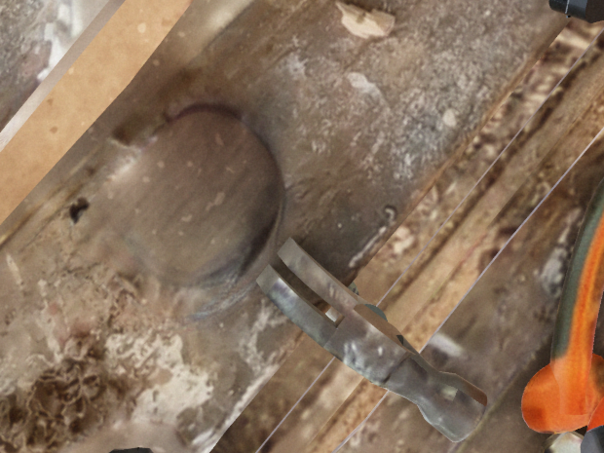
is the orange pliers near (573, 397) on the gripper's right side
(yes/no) Yes
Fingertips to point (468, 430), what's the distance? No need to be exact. 0.29 meters
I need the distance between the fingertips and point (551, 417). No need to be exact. 0.31 meters
